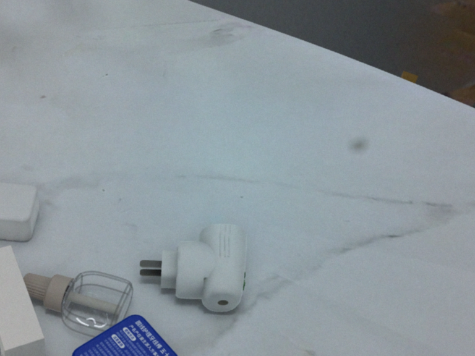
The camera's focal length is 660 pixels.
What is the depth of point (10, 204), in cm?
50.3
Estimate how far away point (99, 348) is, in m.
0.422
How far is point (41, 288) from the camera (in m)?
0.461
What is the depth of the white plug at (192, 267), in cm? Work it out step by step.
True size ≈ 7.6 cm
Edges: (141, 267), (245, 267)
Size in the image = 245 - 141 = 104 px
Depth = focal length · true size / size in the image = 660 · 7.6 / 104 = 48.2 cm
